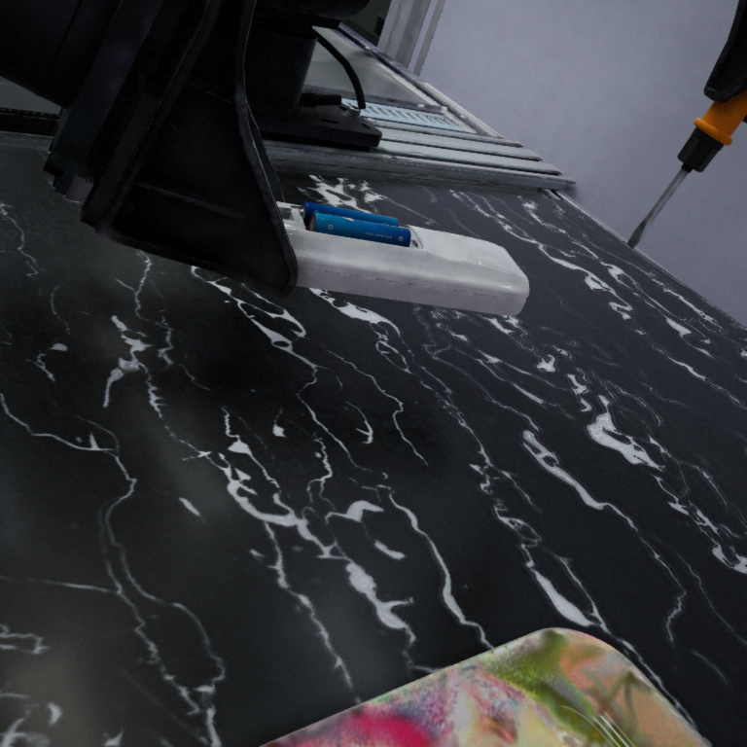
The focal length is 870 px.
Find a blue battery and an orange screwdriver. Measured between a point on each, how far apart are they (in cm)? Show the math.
Blue battery: pixel (378, 231), depth ≈ 36.6 cm
Orange screwdriver: pixel (695, 150), depth ≈ 39.4 cm
Gap in the image plane ≈ 15.0 cm
Depth gap = 39.4 − 36.6 = 2.8 cm
Distance = √(gap in the image plane² + depth gap²) = √(15.0² + 2.8²) = 15.3 cm
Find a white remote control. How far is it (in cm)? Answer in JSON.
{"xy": [428, 273], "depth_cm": 36.9}
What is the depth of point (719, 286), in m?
0.69
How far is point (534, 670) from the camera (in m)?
0.26
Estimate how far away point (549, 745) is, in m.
0.25
